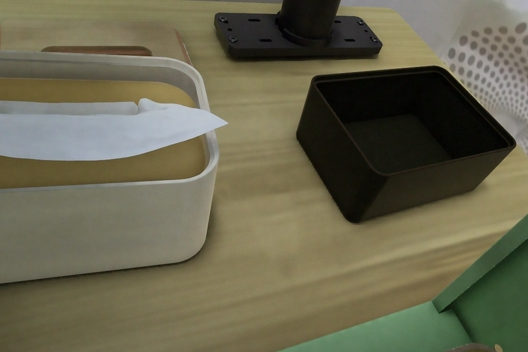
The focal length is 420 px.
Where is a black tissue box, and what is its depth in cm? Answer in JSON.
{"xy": [355, 150], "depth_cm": 31.8}
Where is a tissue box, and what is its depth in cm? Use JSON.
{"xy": [59, 225], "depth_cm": 22.6}
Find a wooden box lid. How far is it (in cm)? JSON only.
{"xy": [161, 34], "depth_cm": 43.4}
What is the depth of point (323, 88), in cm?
37.8
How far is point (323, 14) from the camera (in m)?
0.455
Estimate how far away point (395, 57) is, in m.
0.549
